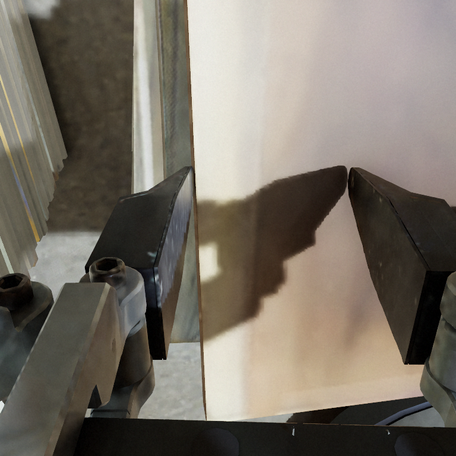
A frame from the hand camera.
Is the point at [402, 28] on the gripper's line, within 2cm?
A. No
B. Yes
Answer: A
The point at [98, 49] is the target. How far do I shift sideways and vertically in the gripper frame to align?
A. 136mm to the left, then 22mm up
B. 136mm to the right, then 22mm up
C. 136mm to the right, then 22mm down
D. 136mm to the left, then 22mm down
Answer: D
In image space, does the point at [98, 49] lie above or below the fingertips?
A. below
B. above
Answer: B
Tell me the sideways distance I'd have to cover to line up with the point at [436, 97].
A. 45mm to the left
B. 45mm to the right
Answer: B
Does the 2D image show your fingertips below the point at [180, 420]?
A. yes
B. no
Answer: B
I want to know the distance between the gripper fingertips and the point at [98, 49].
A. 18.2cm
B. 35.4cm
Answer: B
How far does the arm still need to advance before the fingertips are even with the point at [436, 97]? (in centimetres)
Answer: 0.9cm
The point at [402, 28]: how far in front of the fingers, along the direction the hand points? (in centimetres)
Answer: 1.0cm
